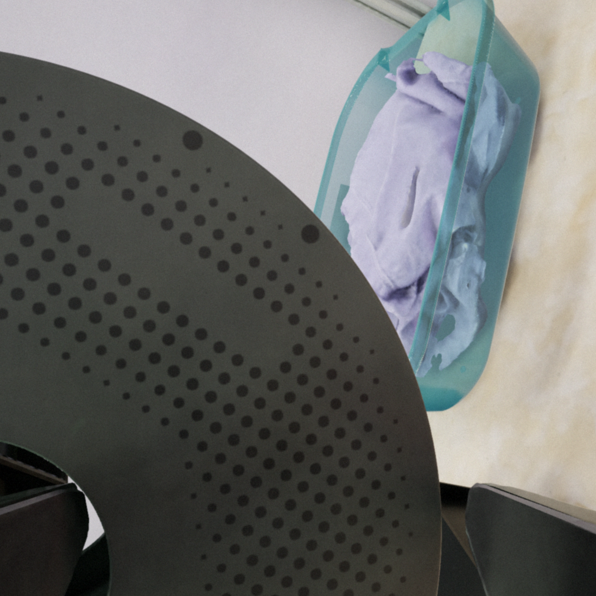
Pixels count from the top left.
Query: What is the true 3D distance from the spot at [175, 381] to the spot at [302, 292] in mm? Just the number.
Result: 32
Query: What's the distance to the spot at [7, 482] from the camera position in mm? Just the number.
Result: 199
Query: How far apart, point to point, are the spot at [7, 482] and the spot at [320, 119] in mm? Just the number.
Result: 648
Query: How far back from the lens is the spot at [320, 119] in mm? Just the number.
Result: 759
